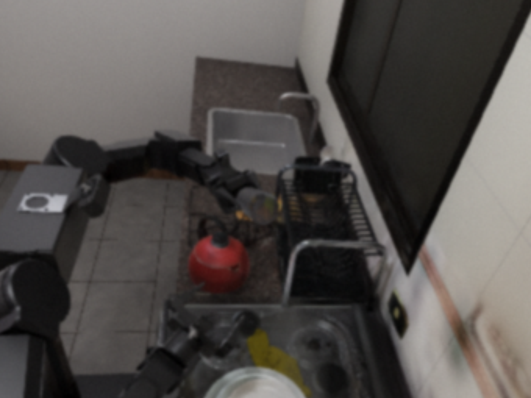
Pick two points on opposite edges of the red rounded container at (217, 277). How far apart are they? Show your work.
True size: about 18.3 cm
Edge pixels: (187, 269), (249, 272)
Apparent size = sqrt((249 - 187)^2 + (272 - 269)^2) = 62 px
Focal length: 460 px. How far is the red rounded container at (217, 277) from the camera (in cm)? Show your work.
Depth = focal length * true size / apparent size = 460 * 18.3 / 62 = 135.8 cm
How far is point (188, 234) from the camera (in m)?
1.561
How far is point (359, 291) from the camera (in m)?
1.460
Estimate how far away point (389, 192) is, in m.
1.431
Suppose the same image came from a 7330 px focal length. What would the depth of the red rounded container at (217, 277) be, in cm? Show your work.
Depth = focal length * true size / apparent size = 7330 * 18.3 / 62 = 2163.5 cm
